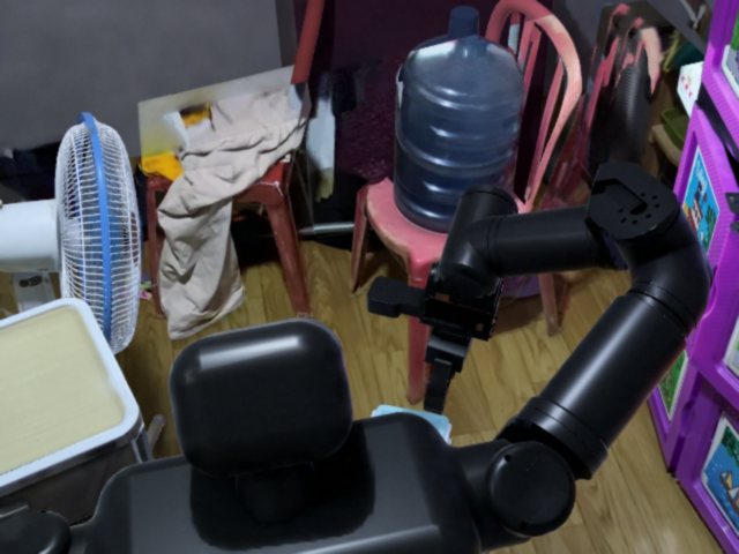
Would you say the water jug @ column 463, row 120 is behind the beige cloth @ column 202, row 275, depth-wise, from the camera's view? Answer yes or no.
no
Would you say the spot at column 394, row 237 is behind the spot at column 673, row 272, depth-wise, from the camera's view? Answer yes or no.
yes
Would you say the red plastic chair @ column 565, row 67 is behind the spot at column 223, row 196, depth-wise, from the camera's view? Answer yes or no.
no
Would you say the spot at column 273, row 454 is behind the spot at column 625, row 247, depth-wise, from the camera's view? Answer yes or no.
no
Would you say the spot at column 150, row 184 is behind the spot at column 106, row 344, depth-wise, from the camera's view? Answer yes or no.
yes
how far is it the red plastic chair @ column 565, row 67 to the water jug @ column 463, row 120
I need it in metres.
0.23 meters
